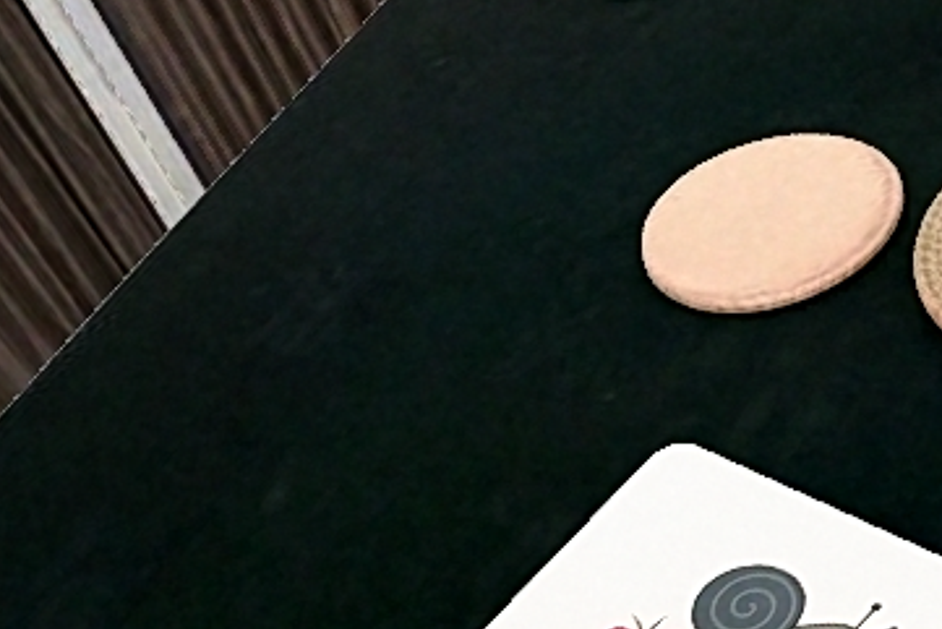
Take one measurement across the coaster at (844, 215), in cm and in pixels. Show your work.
Physical size ≈ 12.0 cm
Edges: (644, 265), (900, 180)
Apparent size = √((900 − 644)² + (265 − 180)²) = 270 px
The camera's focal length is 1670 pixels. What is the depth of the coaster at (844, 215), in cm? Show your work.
Distance = focal length × physical size ÷ apparent size = 1670 × 12.0 ÷ 270 = 74.2 cm
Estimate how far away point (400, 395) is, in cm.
74.0
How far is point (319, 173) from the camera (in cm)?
92.2
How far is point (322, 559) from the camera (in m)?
0.670
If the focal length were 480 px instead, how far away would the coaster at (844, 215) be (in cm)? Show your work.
Distance = focal length × physical size ÷ apparent size = 480 × 12.0 ÷ 270 = 21.3 cm
